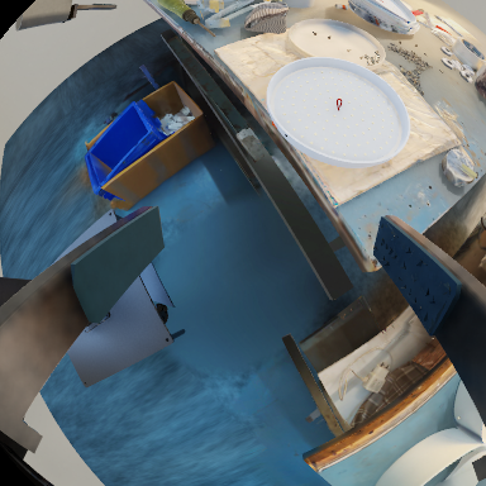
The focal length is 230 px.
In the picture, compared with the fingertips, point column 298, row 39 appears higher.
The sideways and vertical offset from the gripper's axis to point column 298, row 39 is 40mm to the right and 224mm up.
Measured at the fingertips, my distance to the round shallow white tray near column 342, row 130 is 201mm.
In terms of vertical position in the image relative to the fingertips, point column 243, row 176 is further up.
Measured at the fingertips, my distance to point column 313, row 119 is 201mm.
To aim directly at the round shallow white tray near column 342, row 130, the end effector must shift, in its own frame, up.
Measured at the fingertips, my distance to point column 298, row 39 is 378mm.
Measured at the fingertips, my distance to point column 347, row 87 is 268mm.
